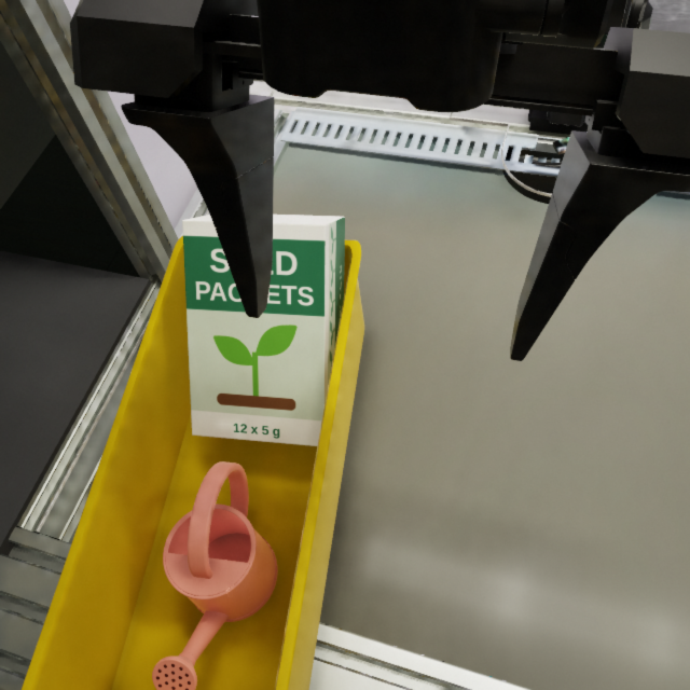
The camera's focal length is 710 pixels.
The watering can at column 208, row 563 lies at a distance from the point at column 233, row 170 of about 23.1 centimetres.
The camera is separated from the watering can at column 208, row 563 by 36.9 centimetres.
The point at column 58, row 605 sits 34.6 centimetres from the camera.
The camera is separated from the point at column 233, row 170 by 21.3 centimetres.
